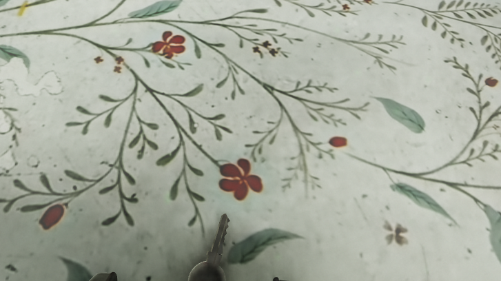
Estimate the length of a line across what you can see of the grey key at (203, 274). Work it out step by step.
Physical span ≈ 1.4 cm
Edge pixels: (189, 273), (225, 276)
Apparent span = √((225 - 189)² + (276 - 273)²) = 36 px
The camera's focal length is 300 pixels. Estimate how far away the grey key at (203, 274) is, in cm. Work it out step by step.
Depth = focal length × physical span / apparent span = 300 × 1.4 / 36 = 11.7 cm
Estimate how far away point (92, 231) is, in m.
0.122
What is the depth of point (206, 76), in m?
0.143
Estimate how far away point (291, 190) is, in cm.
13.0
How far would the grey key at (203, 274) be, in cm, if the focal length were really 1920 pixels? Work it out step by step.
Depth = focal length × physical span / apparent span = 1920 × 1.4 / 36 = 74.7 cm
